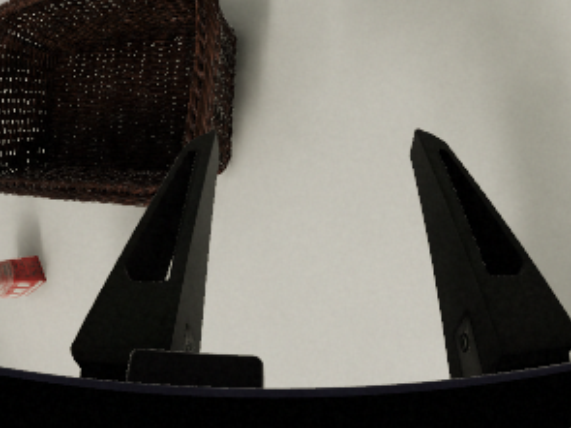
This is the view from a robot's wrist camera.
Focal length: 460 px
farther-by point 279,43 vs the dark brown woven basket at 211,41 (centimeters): 9
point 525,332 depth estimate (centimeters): 7
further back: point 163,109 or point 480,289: point 163,109
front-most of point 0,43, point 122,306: point 122,306
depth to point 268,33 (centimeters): 37
